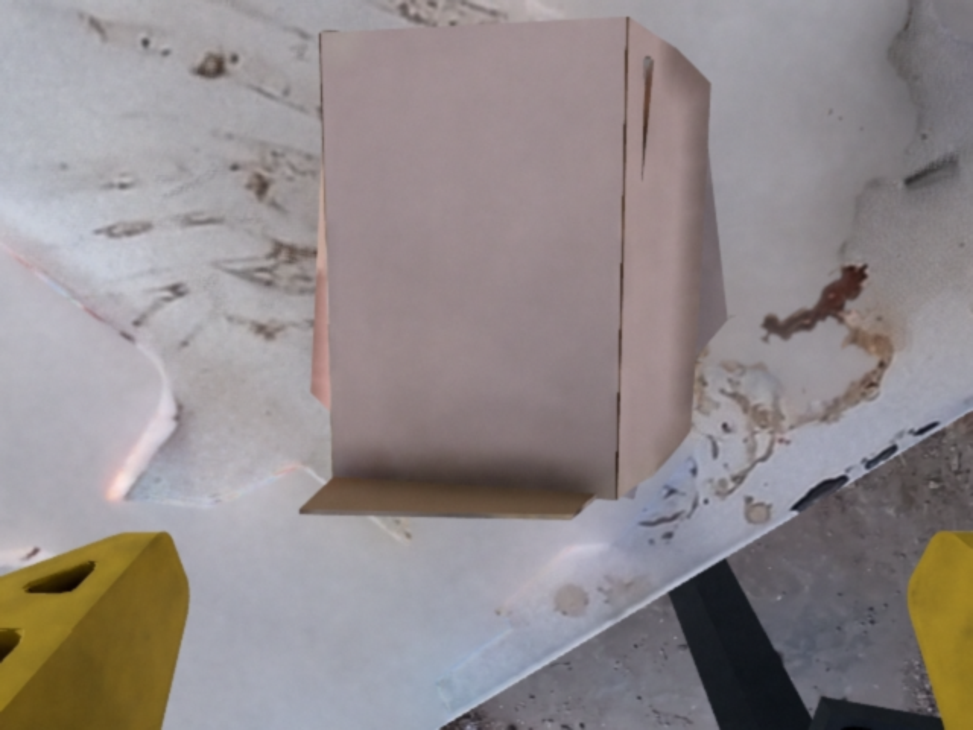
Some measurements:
Q1. Looking at this photo, what's the depth of the small brown cardboard box at x=534, y=154?
A. 7.1 centimetres B. 30.5 centimetres C. 14.8 centimetres
A1. C. 14.8 centimetres

Q2. How far left or right should I steer the arm to line up with the surface at x=408, y=234?
A. 2.3 centimetres right B. 2.3 centimetres left
A2. B. 2.3 centimetres left

Q3. How far to go forward till I'm level with the surface at x=637, y=257?
A. 4.5 centimetres B. 10.9 centimetres C. 7.0 centimetres
A3. C. 7.0 centimetres

Q4. How much more forward travel do the fingers need to be level with the surface at x=408, y=234?
A. 3.9 centimetres B. 7.4 centimetres C. 2.0 centimetres D. 1.1 centimetres
A4. B. 7.4 centimetres

Q5. quick check: the surface at x=637, y=257 left or right of the tool tip
A. left B. right
A5. B. right

Q6. how much to nudge the hand left or right for the surface at x=645, y=139
A. 2.1 centimetres right B. 2.1 centimetres left
A6. A. 2.1 centimetres right

